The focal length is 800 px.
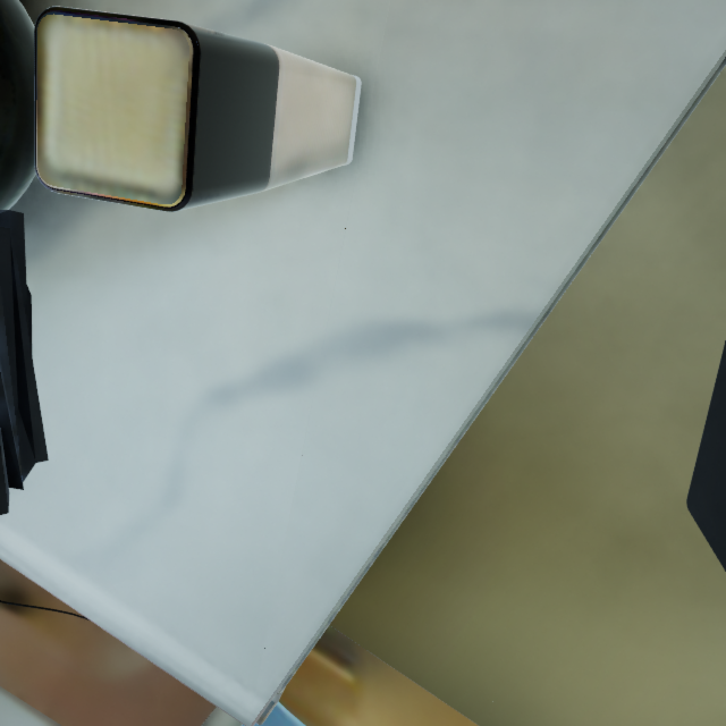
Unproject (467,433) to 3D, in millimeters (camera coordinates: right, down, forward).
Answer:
(139, 94, 1063)

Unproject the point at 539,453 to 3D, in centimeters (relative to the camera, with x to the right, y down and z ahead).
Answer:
(23.0, 11.8, 104.7)

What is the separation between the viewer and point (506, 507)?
1079 millimetres

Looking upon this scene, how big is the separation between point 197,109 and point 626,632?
43.60 inches

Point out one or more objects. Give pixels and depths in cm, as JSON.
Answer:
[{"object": "tapered block", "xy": [310, 123], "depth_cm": 19.7}]

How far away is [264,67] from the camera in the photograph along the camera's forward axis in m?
0.159

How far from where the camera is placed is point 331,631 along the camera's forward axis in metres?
1.120

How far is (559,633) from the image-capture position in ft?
3.652

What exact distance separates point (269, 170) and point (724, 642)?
1.096m

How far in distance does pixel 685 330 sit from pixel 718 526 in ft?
3.119

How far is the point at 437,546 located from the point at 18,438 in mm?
1076

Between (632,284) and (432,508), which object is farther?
(432,508)

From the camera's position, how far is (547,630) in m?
1.116

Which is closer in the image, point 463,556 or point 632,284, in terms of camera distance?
point 632,284

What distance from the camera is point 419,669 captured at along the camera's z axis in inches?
46.63

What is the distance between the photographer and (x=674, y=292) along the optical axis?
951 mm

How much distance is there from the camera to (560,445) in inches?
40.82

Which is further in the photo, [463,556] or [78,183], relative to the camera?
[463,556]
